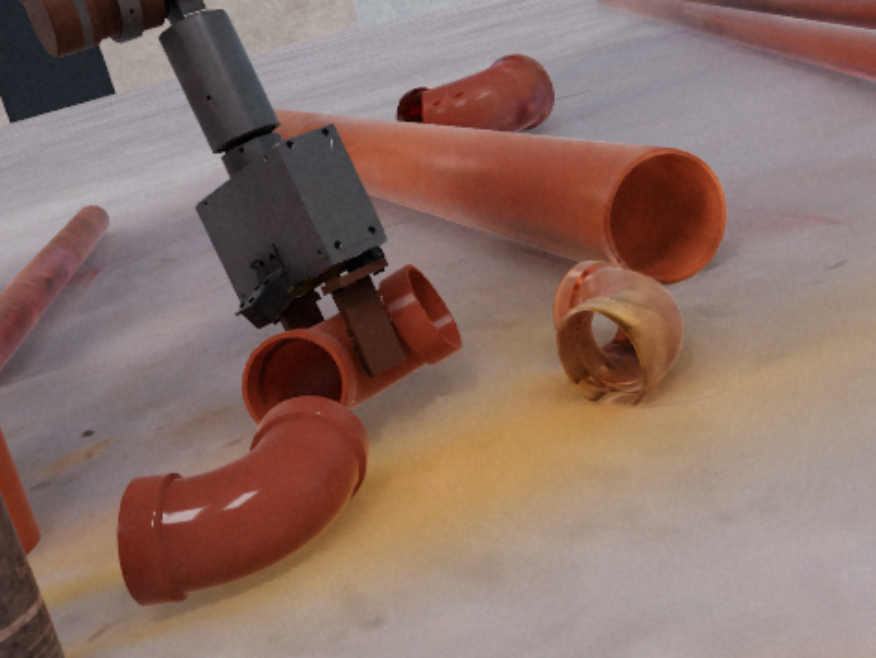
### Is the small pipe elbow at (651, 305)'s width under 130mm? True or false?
true

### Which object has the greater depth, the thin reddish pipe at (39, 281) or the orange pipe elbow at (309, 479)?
the thin reddish pipe

